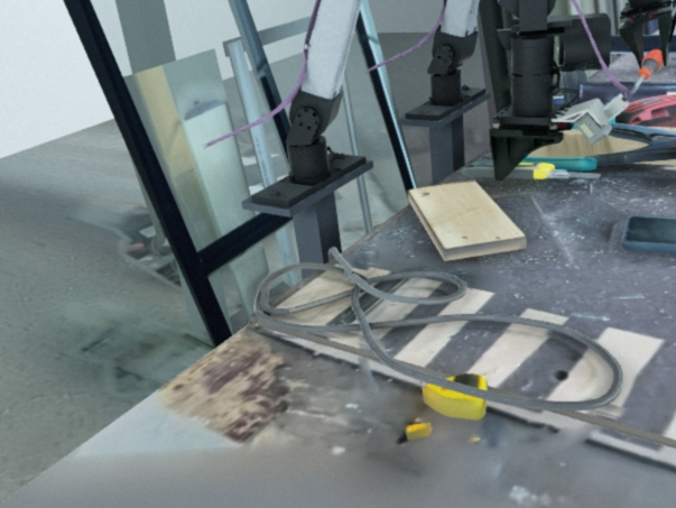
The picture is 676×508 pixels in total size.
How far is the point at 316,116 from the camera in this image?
1.08m

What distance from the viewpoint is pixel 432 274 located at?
33.93 inches

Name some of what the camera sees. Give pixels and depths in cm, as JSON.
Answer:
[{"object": "short wooden block", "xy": [453, 229], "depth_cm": 94.6}, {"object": "orange grey screwdriver", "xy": [654, 62], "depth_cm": 119.9}, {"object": "black phone", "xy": [668, 241], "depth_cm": 85.7}]

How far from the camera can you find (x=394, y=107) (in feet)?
8.54

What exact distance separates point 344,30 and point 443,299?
45.3cm

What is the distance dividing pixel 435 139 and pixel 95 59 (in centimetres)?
82.6

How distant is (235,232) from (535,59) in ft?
3.92

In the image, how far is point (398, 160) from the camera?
8.579ft

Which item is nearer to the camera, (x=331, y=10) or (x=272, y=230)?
(x=331, y=10)

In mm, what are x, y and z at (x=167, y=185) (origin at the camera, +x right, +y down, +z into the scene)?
(-435, -174, 1859)

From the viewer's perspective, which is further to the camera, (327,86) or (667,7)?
(667,7)

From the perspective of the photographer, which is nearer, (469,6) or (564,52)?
(564,52)

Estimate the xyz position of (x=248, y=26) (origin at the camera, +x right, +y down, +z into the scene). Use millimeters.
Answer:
(-259, -657, 2107)

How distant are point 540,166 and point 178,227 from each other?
1.08 m

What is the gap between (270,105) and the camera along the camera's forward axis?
7.108ft

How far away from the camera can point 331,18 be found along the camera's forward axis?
1.03 m

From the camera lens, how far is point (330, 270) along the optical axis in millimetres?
908

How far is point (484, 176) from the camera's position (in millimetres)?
1107
